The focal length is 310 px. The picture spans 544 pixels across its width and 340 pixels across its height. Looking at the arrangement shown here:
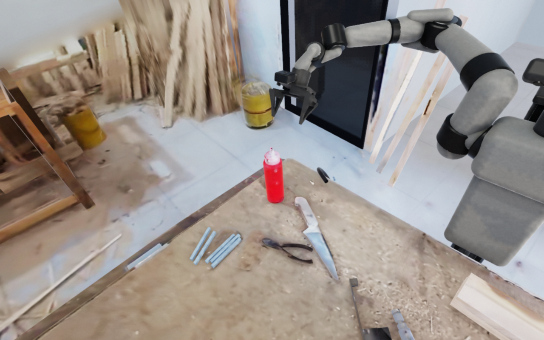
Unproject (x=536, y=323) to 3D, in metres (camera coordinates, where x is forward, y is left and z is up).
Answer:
(0.610, -0.526, -0.305)

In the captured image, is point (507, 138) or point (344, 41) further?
point (344, 41)

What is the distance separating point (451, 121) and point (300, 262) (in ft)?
1.701

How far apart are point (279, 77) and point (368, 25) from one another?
282 mm

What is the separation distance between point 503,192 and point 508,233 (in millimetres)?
129

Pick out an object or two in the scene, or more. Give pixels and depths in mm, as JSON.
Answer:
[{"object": "red glue bottle", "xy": [276, 174], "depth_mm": 901}, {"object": "knife", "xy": [319, 238], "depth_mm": 876}, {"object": "black handled pliers", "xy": [266, 242], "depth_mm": 874}, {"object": "pale wooden board", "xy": [500, 312], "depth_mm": 628}, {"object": "pneumatic nail gun", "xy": [372, 333], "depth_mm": 670}]

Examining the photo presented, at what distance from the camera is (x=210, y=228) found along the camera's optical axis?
929 millimetres

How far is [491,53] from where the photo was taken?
2.186 ft

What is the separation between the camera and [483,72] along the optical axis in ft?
2.118

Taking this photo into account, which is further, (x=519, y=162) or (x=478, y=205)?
(x=478, y=205)

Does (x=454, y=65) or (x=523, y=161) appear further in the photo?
(x=454, y=65)

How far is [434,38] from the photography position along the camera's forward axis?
80.7cm

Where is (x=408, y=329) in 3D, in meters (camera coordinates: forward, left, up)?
(0.663, -0.295, -0.345)

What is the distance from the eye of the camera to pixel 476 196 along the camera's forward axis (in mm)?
781

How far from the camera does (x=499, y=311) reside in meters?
0.629

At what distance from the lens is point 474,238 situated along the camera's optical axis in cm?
85.3

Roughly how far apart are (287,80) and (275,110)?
14.6 centimetres

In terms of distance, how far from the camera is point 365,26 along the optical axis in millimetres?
819
